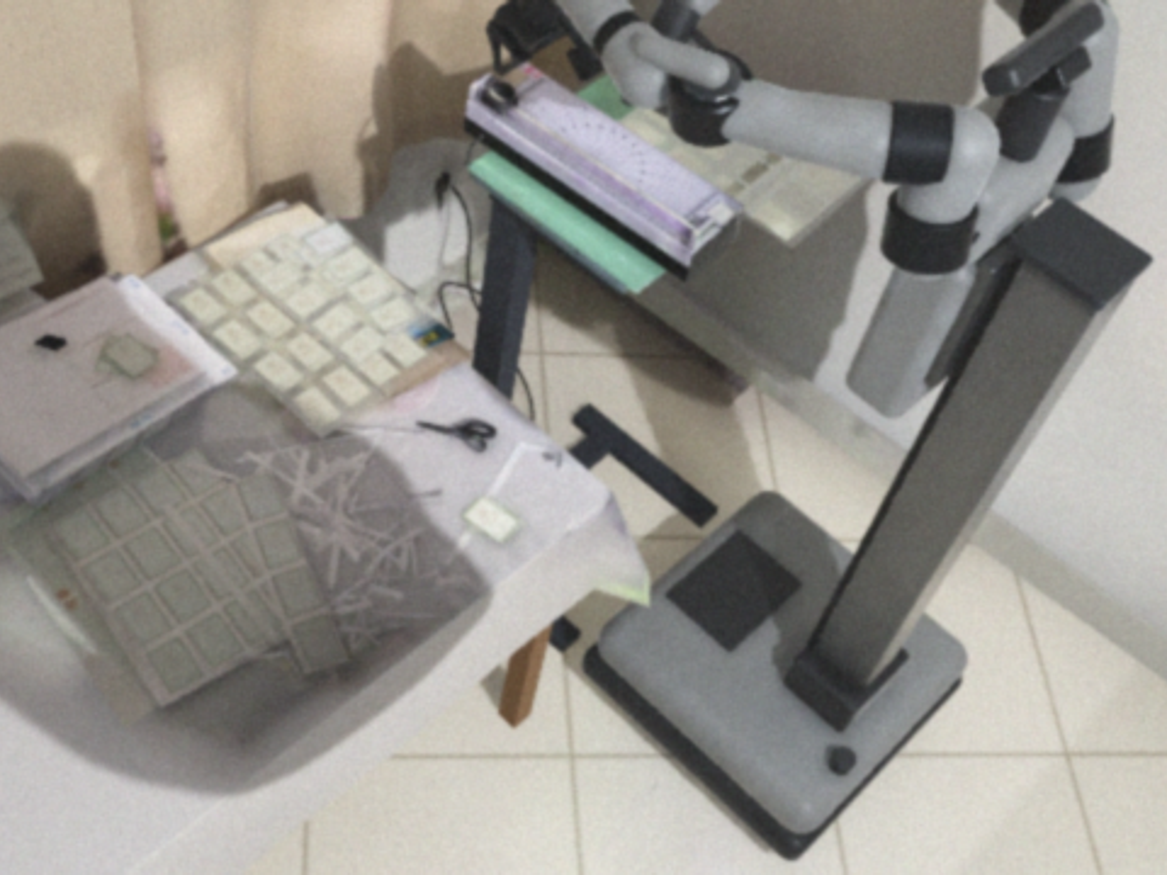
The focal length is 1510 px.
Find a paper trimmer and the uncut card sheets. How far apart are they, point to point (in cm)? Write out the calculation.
Paper trimmer: pixel (645, 176), depth: about 198.0 cm
Uncut card sheets: pixel (151, 552), depth: about 193.1 cm
Offset in the image plane: about 80.2 cm
Depth offset = 198.0 - 193.1 = 4.9 cm
Distance = sqrt(offset in the image plane^2 + depth offset^2) = sqrt(80.2^2 + 4.9^2) = 80.3 cm
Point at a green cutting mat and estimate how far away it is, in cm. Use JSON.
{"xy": [638, 271], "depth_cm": 196.8}
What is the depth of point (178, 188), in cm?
216.8
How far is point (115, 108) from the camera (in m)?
1.98
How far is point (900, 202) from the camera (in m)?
1.60
